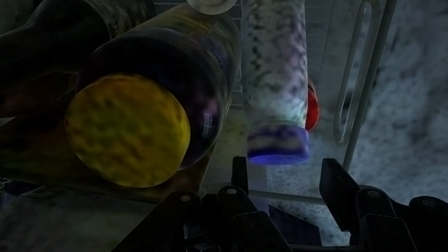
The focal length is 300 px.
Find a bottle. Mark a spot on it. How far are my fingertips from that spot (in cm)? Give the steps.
Where the fingertips would meet: pixel (281, 170), depth ≈ 16.9 cm
Bottle: pixel (269, 103), depth ≈ 16.4 cm
Forward = object depth − fingertip depth = 16.4 − 16.9 = -0.5 cm
Right of the fingertips ≈ -0.8 cm
Down from the fingertips ≈ -3.8 cm
Total distance = √(forward² + right² + down²) = √((-0.5)² + (-0.8)² + (-3.8)²) = 3.9 cm
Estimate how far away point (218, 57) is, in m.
0.172
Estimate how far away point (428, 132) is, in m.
0.284
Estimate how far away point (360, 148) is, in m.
0.302
